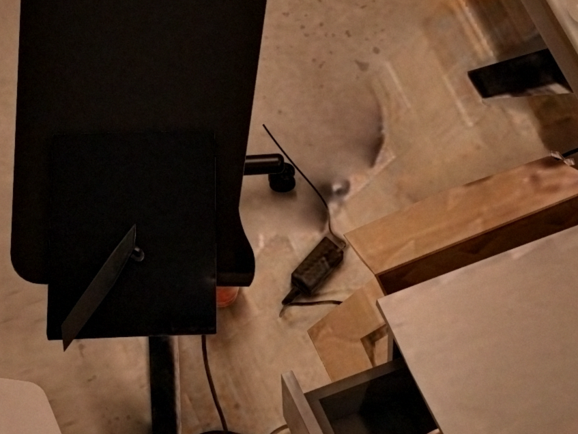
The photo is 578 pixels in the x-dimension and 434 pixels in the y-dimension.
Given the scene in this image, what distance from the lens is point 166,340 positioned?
4.533 metres

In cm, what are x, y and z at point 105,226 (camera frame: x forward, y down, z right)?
(398.5, 1.5, -28.3)

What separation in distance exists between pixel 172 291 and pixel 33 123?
39.3cm

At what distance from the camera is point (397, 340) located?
366.0cm

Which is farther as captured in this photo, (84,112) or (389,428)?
(84,112)

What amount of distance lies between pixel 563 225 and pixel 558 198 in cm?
8.0

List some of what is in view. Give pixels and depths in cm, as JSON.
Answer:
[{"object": "dark grey strip", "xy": [108, 278], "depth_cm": 391.5}, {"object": "power adapter", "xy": [326, 258], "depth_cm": 467.8}]

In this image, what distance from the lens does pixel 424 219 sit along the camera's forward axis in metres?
4.377

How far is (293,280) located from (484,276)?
995mm

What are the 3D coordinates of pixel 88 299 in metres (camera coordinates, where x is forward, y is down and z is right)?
(3.890, 0.125, -0.301)

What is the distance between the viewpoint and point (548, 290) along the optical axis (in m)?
3.698

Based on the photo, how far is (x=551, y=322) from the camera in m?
3.671

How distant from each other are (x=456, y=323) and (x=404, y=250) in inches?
25.58

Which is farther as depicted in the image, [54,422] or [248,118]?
[248,118]

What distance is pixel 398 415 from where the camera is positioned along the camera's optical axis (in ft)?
12.628

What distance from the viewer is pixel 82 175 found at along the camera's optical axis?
13.233 feet

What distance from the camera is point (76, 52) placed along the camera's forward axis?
4177 mm
